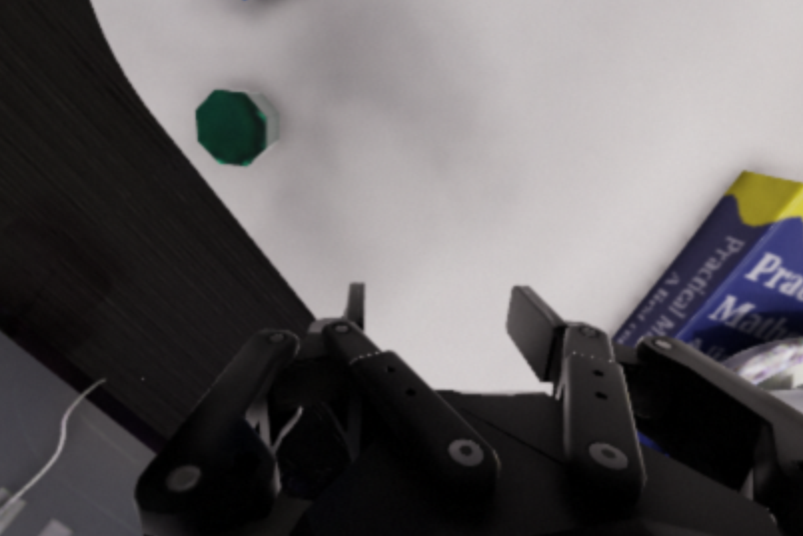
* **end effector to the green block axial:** 2.7 inches
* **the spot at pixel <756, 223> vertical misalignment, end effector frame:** Up by 0.5 inches
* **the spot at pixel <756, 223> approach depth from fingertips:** 3.1 inches
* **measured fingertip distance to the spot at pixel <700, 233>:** 8.9 inches
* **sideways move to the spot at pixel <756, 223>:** Right by 8.1 inches
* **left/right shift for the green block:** Left by 3.9 inches
